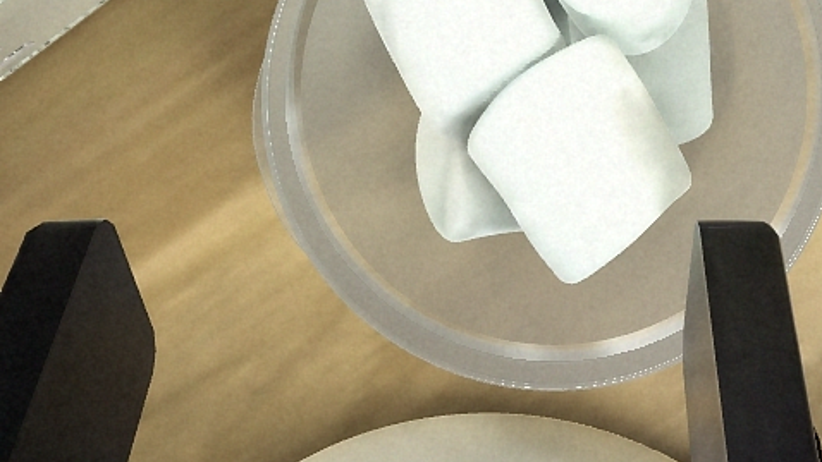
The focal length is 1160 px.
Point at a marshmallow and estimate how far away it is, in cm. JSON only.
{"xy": [604, 182], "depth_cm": 18.2}
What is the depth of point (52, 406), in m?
0.092
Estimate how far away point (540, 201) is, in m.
0.185
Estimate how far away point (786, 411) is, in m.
0.088
